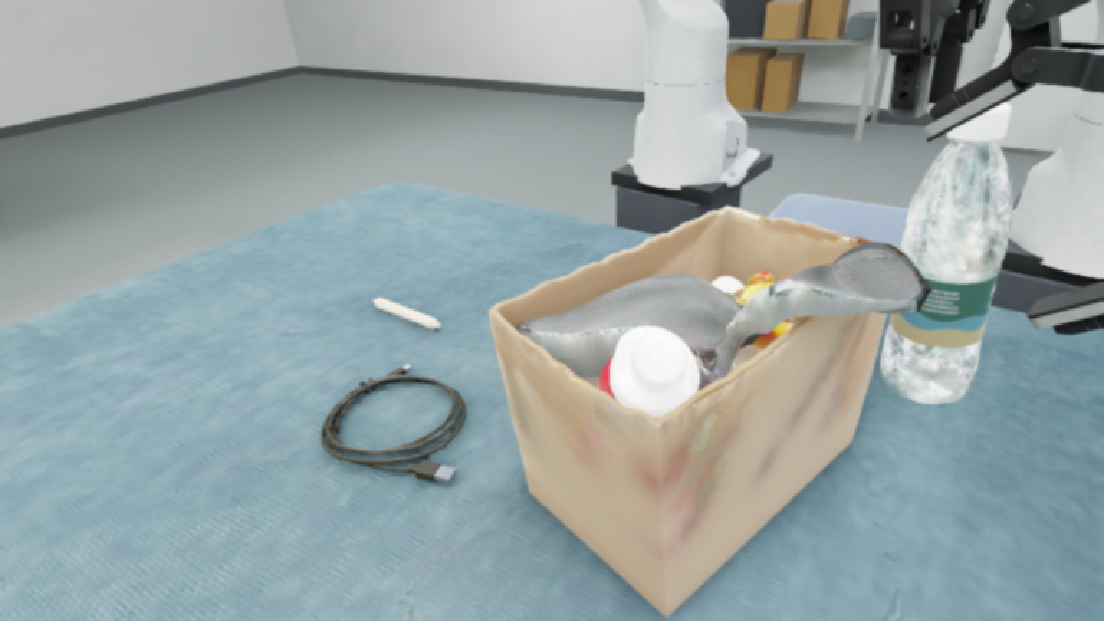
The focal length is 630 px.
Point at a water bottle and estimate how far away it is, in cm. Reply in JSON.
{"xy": [937, 224], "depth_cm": 42.7}
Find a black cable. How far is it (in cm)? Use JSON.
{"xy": [433, 470], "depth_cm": 44.9}
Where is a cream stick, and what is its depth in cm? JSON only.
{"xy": [401, 311], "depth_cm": 64.9}
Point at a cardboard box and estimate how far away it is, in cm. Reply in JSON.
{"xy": [614, 472], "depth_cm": 30.8}
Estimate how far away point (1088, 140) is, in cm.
60.0
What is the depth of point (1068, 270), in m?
0.631
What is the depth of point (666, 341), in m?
0.272
